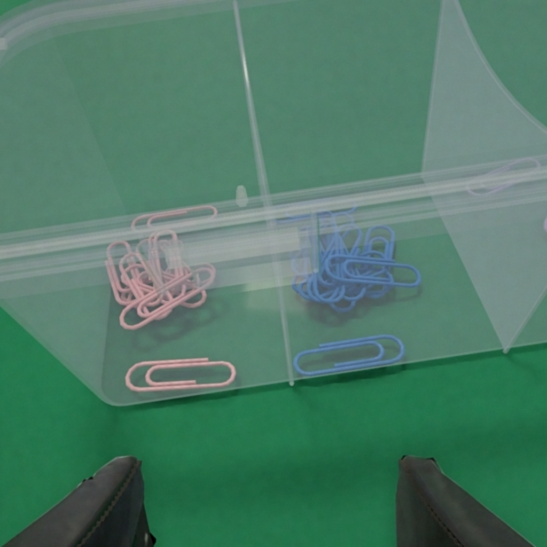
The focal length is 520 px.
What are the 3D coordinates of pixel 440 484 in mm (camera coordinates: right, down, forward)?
(22, 27, 67)

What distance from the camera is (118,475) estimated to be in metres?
0.070

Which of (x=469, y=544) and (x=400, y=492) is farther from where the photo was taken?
(x=400, y=492)

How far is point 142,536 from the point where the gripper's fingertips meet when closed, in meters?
0.020

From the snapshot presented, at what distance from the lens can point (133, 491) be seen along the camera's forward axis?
0.071 m

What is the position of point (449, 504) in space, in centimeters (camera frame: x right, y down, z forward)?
(2.1, 2.7, 6.1)

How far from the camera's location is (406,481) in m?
0.071

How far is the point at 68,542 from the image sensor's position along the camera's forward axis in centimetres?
5.3

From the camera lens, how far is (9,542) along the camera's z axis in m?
0.053

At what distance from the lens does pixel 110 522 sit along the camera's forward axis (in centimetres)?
6.1

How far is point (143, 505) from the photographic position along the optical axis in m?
0.079

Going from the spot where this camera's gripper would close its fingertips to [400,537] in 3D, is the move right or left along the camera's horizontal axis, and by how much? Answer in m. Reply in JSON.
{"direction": "right", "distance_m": 0.019}

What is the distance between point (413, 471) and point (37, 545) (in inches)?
1.84

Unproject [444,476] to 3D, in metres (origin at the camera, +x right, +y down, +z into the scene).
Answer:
(0.023, 0.027, 0.070)

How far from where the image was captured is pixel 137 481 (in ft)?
0.241

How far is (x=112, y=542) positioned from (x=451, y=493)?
1.63 inches

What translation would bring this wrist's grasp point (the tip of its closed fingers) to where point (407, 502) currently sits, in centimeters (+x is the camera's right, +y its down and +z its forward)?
(1.9, -0.2, -0.8)

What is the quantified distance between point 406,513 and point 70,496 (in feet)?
0.145

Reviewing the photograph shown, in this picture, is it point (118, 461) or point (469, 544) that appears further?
point (118, 461)

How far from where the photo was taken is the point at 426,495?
0.212 ft
